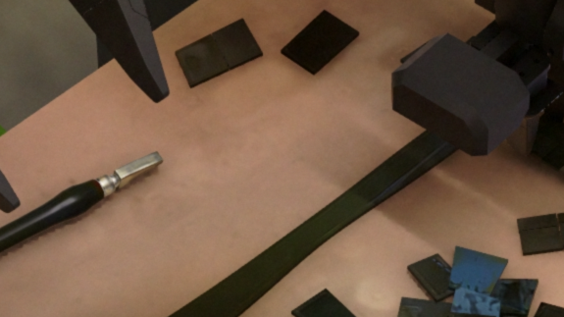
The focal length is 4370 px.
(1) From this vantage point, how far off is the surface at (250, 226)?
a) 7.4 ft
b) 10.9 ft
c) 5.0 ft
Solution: a) 7.4 ft
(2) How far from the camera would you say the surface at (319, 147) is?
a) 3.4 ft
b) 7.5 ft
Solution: b) 7.5 ft
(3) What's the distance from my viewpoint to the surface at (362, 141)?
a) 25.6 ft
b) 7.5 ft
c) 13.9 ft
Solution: b) 7.5 ft
